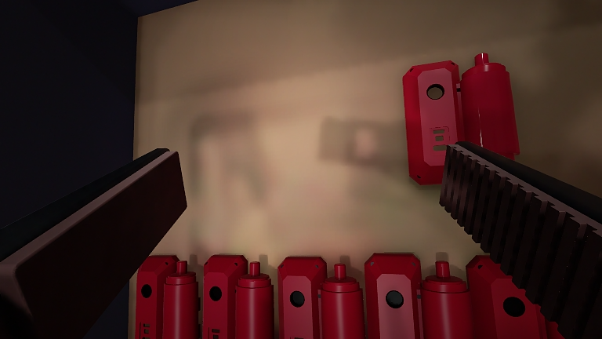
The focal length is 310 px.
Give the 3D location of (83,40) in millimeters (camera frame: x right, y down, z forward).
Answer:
(-201, -119, 283)

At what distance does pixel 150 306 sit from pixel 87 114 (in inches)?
7.18

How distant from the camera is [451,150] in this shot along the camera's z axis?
0.089 meters

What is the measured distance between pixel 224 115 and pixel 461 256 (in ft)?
0.766

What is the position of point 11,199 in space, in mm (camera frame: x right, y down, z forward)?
(-207, 22, 219)

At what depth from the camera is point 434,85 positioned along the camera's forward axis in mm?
224

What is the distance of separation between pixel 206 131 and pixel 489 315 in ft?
0.888

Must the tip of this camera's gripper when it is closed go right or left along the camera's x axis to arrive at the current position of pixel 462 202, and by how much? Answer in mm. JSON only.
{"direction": "right", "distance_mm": 40}

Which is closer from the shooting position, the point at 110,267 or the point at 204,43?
the point at 110,267

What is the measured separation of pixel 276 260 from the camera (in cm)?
26.2

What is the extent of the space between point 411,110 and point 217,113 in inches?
7.03

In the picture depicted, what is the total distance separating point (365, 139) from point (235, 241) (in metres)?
0.145

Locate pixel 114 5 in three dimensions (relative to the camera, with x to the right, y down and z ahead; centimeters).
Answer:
(-19.4, -17.1, 32.0)

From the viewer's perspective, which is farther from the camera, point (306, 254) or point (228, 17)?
point (228, 17)

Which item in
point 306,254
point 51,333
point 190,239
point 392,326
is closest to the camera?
point 51,333

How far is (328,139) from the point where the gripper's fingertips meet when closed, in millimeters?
156

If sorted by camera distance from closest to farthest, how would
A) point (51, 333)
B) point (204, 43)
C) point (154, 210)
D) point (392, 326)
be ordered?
point (51, 333) → point (154, 210) → point (392, 326) → point (204, 43)

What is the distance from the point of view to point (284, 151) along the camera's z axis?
0.273 metres

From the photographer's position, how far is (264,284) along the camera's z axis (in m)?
0.242

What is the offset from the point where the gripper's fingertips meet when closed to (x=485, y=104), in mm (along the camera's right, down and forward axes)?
(119, -41, 95)

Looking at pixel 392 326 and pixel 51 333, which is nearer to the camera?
pixel 51 333

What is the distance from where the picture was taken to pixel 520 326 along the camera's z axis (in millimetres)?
188

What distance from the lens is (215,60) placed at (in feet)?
1.009

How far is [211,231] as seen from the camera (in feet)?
0.935

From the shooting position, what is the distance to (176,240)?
295 mm

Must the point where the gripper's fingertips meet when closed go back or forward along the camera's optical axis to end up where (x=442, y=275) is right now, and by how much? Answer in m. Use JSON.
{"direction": "forward", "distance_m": 0.098}

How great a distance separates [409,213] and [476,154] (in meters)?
0.162
